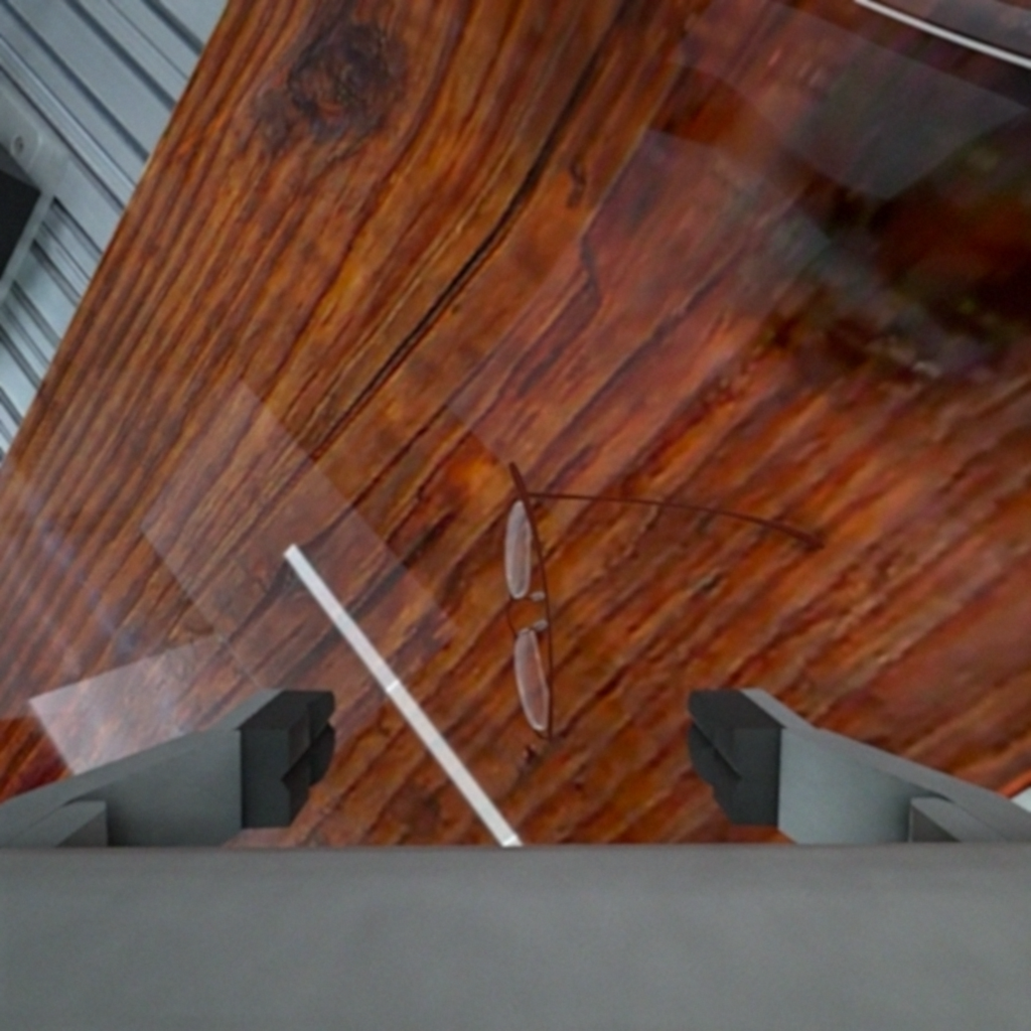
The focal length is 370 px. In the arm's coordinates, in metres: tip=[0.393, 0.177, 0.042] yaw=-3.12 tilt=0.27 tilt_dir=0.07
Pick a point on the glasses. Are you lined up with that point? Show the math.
Glasses: pixel (519, 561)
Going straight down, the gripper lands at: (571, 589)
Error right in the picture ≈ -0.027 m
Error up in the picture ≈ 0.016 m
Picture right, in the arm's axes = (cos(yaw), sin(yaw)) = (cos(-3.12), sin(-3.12)) = (-1.000, -0.022)
Picture up, in the arm's axes = (-sin(yaw), cos(yaw)) = (0.022, -1.000)
Move = error right * picture right + error up * picture up = -0.027 * (-1.000, -0.022) + 0.016 * (0.022, -1.000) = (0.027, -0.015) m
Target = tip + move = (0.393, 0.177) + (0.027, -0.015) = (0.420, 0.162) m
Distance to move = sqrt(0.027^2 + (-0.015)^2) = 0.031 m
Lined up (within 0.02 m)? 0.031 >= 0.02, so no
